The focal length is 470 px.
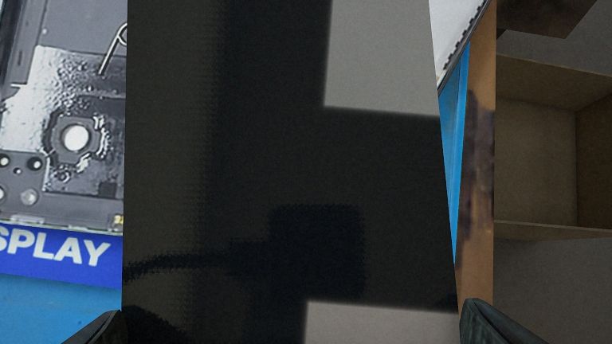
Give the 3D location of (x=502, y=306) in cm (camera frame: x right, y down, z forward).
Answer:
(38.6, 26.4, 92.5)

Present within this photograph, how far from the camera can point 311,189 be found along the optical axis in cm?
10.6

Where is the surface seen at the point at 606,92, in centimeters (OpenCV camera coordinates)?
(47.9, -12.6, 75.1)

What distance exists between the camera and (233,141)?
10.7 centimetres

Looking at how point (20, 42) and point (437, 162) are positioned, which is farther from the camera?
point (20, 42)

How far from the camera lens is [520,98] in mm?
834

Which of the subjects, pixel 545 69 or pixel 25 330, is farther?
pixel 545 69

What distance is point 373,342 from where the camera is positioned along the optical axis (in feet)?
0.33

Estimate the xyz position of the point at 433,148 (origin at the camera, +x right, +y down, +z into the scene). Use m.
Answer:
(0.029, -0.005, 0.108)

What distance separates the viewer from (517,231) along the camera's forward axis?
2.499ft

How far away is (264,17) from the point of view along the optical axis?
0.369 feet

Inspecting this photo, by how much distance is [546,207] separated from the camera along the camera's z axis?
814 mm

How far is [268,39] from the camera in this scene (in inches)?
4.39

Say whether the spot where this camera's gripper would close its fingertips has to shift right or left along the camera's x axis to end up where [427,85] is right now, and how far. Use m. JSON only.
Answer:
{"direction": "right", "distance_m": 0.031}

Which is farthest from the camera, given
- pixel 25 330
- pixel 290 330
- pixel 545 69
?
pixel 545 69

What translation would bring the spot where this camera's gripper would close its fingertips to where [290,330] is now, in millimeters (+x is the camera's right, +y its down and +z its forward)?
(0, 1, 2)

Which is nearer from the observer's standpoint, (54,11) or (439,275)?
(439,275)

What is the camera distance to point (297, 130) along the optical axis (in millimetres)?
108

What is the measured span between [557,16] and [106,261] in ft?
2.22

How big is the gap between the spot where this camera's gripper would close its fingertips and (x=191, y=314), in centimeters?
2.2

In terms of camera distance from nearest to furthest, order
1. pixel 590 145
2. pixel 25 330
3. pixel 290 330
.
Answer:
1. pixel 290 330
2. pixel 25 330
3. pixel 590 145

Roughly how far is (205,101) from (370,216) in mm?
46

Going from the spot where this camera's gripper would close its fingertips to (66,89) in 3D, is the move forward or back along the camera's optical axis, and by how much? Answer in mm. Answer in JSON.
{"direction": "forward", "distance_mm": 101}

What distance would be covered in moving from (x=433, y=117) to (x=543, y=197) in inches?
31.75

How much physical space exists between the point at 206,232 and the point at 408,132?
5.1cm

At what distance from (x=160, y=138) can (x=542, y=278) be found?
0.99 metres

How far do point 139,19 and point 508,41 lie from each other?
106.0 centimetres
